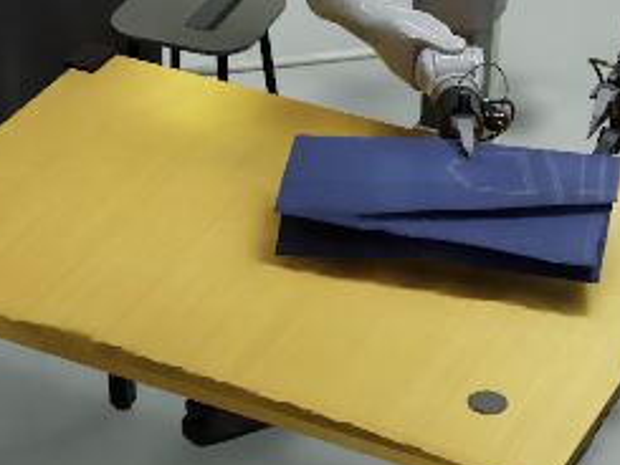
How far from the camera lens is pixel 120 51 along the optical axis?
15.849 feet

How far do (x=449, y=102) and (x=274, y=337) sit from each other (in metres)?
0.521

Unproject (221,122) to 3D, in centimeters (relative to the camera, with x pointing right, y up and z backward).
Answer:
(-15.2, 18.8, -395.7)

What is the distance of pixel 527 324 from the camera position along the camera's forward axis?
11.343 feet

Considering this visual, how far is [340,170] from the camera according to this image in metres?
3.596

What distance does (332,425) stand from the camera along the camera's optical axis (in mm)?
3247

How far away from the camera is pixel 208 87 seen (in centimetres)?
406.1

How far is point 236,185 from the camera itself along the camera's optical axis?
12.419 feet

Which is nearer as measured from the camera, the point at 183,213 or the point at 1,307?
the point at 1,307

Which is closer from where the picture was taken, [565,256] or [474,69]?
[565,256]

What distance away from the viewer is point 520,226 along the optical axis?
349.9 cm

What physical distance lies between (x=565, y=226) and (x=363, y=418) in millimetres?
475

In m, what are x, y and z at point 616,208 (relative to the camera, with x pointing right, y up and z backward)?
(0.492, 0.038, -3.731)

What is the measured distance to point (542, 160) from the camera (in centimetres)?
359.3

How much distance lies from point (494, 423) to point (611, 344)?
26.5 centimetres

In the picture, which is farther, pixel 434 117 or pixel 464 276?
pixel 434 117

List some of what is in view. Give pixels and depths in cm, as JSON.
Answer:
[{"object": "blue jeans", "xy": [418, 205], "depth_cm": 351.2}, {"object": "gray stool", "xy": [206, 16], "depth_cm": 449.1}]

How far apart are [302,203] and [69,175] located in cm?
46.7
